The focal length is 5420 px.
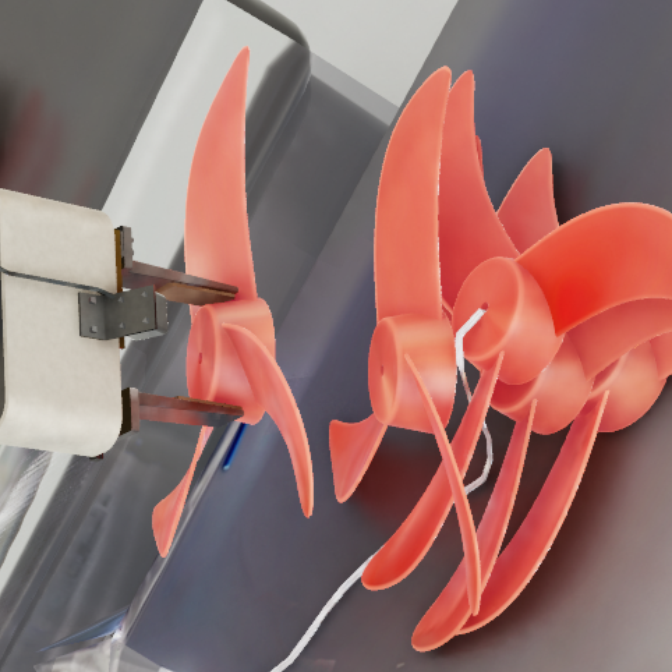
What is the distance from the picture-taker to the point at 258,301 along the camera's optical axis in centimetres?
327.5

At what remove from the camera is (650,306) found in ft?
10.583

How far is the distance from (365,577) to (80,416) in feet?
0.825

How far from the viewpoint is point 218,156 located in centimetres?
331.4

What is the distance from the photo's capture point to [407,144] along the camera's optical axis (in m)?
3.302

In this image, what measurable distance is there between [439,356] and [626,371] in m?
0.113

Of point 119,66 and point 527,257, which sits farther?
point 119,66

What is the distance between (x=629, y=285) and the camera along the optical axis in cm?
319.9

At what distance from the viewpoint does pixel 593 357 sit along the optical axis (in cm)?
327.1

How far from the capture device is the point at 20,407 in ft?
10.300

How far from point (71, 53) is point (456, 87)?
0.337 m

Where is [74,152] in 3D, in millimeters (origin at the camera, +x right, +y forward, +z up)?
(-172, 3577, 121)

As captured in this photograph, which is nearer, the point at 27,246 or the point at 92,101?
the point at 27,246

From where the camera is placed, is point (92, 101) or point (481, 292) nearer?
point (481, 292)

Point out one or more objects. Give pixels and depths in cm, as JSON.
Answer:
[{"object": "red fan blade", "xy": [212, 225], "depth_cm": 331.2}]

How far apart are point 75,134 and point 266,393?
448 mm

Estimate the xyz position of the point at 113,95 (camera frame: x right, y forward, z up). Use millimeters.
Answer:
(-146, 3566, 158)

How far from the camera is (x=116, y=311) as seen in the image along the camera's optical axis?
318.8 cm
